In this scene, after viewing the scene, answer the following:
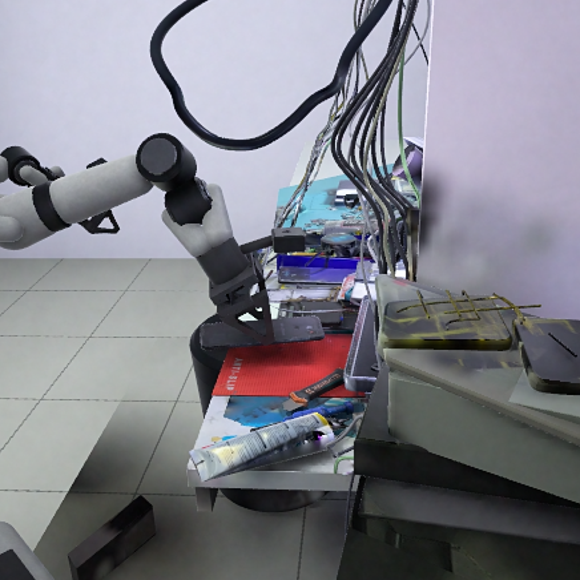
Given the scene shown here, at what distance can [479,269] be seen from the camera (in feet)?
2.040

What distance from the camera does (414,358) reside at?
20.07 inches

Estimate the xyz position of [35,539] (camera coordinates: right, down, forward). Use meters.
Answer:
(-0.629, 0.616, 1.745)

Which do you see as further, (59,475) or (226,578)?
(59,475)

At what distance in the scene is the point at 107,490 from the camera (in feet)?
6.260

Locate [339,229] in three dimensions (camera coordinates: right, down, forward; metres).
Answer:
(0.098, -0.118, 1.366)

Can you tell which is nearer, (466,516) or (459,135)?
(466,516)

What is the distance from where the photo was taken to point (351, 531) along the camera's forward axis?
1.618 feet

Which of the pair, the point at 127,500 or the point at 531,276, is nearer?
the point at 531,276

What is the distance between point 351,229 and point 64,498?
3.673 ft

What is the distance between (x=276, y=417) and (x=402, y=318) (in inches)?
12.98

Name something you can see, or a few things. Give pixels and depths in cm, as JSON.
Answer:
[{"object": "glue tube", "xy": [257, 454], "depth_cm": 72.3}, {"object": "dark rectangular block", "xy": [97, 558], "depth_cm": 158.8}, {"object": "black phone", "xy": [288, 326], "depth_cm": 96.8}]

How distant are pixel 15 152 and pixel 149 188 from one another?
23.19 inches

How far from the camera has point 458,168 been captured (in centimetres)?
58.9

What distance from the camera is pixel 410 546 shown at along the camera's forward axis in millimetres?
478

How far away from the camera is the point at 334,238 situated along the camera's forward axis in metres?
1.247

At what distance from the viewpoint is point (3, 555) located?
140.9 cm

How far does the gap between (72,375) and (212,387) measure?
39.58 inches
